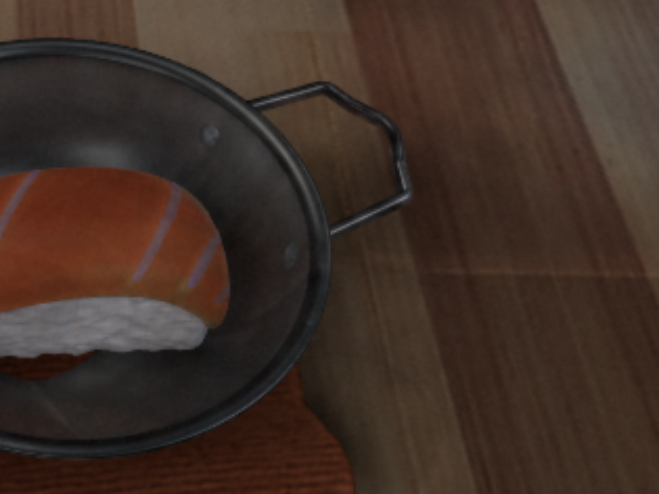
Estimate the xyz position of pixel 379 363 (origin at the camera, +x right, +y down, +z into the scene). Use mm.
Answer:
(11, 26, 256)

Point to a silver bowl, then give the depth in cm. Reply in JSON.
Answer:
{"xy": [3, 86], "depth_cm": 23.6}

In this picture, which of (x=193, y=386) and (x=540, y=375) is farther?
(x=540, y=375)

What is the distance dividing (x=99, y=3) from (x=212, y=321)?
0.119m

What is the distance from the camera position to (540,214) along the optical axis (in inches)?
11.60

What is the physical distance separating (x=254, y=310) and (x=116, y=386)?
31 mm

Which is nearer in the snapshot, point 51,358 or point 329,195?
point 51,358

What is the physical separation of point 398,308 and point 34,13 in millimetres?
121

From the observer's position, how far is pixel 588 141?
12.39 inches

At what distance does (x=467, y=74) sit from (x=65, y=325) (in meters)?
0.150

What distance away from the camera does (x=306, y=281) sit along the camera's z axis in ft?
0.711

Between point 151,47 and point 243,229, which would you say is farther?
point 151,47

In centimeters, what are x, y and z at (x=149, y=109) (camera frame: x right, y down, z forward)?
(-3.8, -2.9, 24.5)

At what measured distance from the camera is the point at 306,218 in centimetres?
22.5

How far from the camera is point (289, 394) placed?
23.3 centimetres

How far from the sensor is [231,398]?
196mm

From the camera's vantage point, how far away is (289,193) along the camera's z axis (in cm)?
23.1

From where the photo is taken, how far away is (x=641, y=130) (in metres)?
0.322
